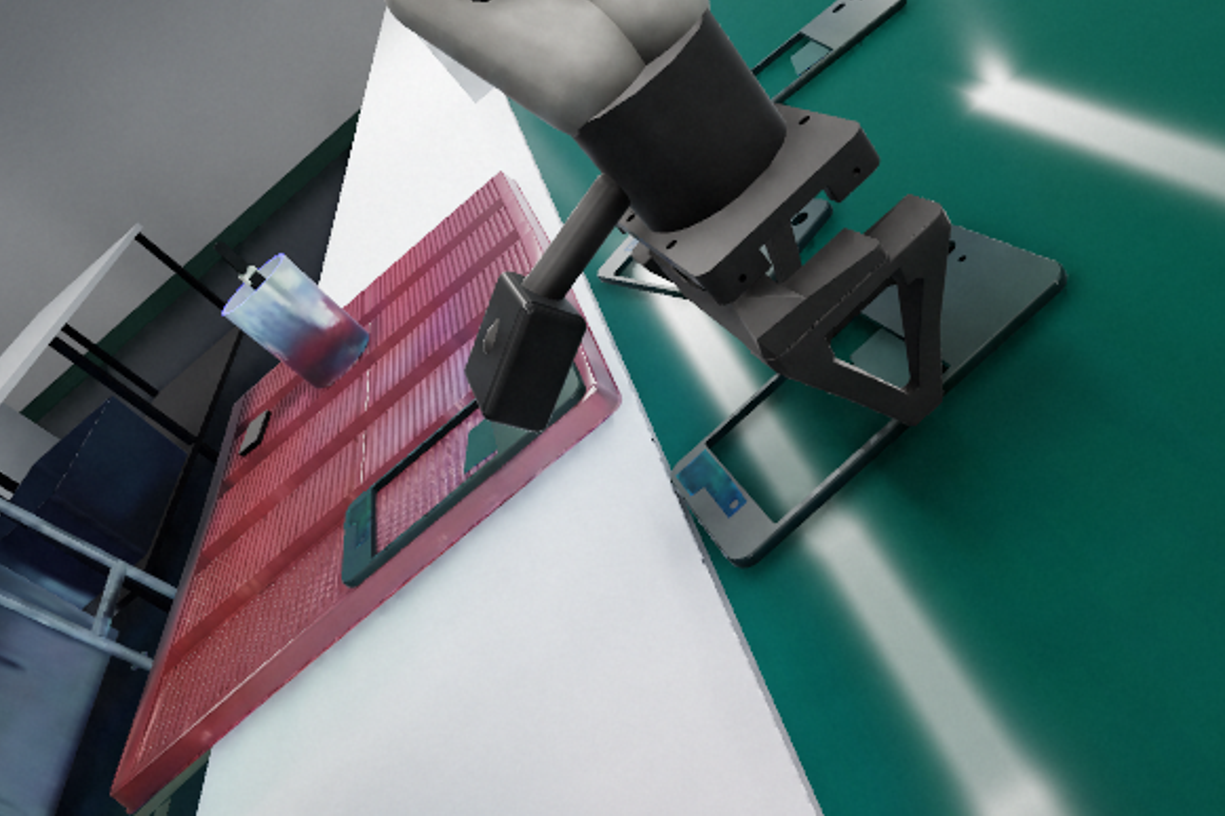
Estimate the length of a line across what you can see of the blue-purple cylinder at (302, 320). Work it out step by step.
True span ≈ 6.1 cm
Opposite edges: (272, 353), (326, 294)
Span in the image = √((326 − 272)² + (353 − 294)²) = 80 px
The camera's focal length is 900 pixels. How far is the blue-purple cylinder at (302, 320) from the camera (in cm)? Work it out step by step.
Distance from the camera = focal length × true span / span in the image = 900 × 6.1 / 80 = 68.6 cm
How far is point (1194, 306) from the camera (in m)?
0.285
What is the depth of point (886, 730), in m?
0.254
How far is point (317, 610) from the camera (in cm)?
47.1
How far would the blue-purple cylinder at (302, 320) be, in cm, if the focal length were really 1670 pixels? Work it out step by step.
Distance from the camera = focal length × true span / span in the image = 1670 × 6.1 / 80 = 127.3 cm
